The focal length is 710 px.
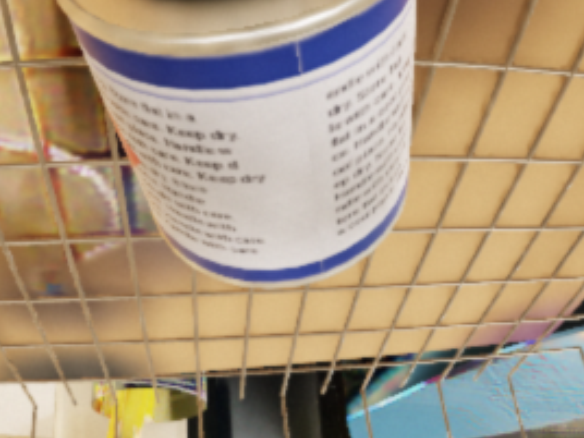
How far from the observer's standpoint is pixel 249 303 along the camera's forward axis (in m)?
0.30

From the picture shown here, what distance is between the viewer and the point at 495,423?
0.48 m

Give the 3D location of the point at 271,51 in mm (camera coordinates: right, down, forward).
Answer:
(-3, -26, 106)

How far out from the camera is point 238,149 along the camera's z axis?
12.4 centimetres

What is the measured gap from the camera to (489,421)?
47.9 cm

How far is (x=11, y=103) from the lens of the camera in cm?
19.3

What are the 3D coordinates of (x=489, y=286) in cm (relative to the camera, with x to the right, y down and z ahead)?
(9.2, 3.1, 32.0)

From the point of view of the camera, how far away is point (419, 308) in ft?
1.08

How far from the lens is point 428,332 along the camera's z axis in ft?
1.16

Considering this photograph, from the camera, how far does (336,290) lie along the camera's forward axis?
30.6 centimetres

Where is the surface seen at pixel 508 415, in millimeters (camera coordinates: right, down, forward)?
(155, 138, 476)

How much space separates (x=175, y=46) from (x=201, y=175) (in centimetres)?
3.3

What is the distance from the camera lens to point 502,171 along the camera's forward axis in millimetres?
248

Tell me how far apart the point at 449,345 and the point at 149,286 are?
6.77 inches
